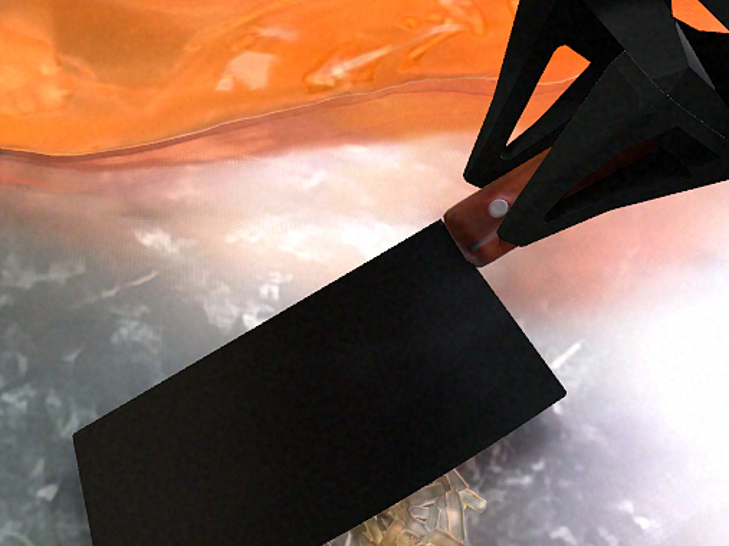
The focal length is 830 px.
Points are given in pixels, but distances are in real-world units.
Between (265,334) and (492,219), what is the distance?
0.098 m

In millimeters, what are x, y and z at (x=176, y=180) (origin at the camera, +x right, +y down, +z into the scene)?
(-103, -51, 449)

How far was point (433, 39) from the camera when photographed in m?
0.385

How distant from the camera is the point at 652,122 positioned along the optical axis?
0.768ft

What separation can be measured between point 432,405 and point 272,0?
0.252 meters

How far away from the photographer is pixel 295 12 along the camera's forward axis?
42.1cm

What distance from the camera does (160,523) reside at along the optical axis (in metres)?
0.300

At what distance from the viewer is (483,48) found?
388 mm

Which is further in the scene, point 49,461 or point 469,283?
point 49,461

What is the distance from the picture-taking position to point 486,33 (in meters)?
0.384

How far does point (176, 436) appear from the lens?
314mm

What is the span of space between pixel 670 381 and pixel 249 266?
205 mm

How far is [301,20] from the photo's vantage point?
1.361 feet

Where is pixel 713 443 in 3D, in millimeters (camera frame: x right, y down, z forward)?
(148, 72, 355)

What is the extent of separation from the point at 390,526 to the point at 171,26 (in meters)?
0.301

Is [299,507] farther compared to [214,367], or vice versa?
[214,367]

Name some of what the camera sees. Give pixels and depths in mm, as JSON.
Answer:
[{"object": "cleaver", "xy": [388, 371], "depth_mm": 295}]

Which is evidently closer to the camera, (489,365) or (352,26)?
(489,365)
